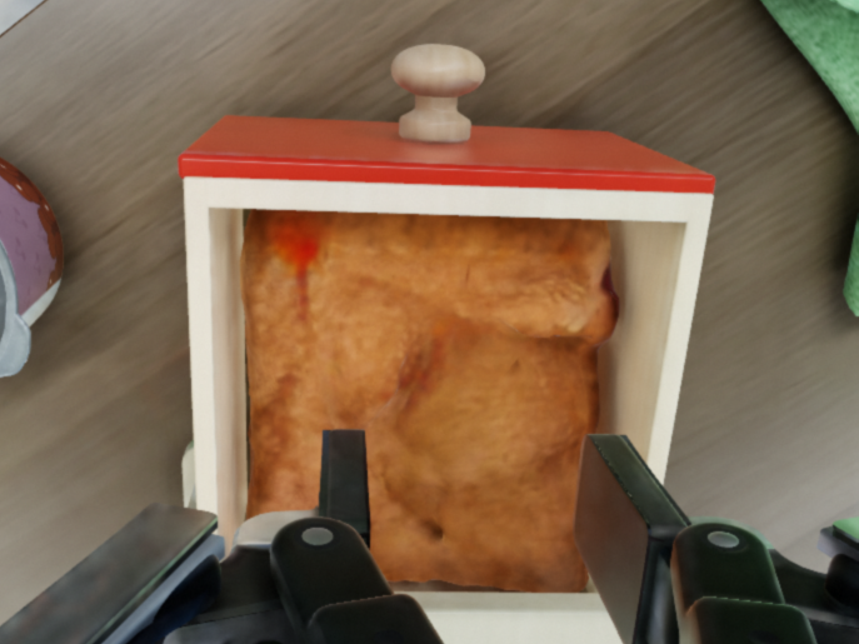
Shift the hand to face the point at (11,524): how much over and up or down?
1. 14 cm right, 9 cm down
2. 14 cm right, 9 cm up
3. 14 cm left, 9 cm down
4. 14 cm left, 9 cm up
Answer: 3. 14 cm left, 9 cm down
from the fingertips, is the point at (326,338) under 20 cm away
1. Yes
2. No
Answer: 1. Yes
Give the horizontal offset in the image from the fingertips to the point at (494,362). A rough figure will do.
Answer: 2 cm right
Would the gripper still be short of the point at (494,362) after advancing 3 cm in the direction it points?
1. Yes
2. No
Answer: 1. Yes
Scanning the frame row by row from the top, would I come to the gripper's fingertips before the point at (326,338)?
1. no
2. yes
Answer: 1. no
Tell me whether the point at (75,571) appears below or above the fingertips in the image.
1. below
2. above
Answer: 1. below
